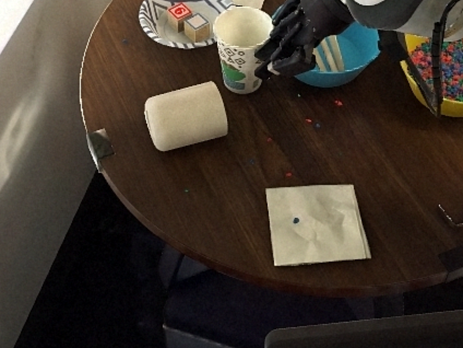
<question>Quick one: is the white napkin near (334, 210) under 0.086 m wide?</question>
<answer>no</answer>
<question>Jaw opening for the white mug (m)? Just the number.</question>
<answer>0.080</answer>
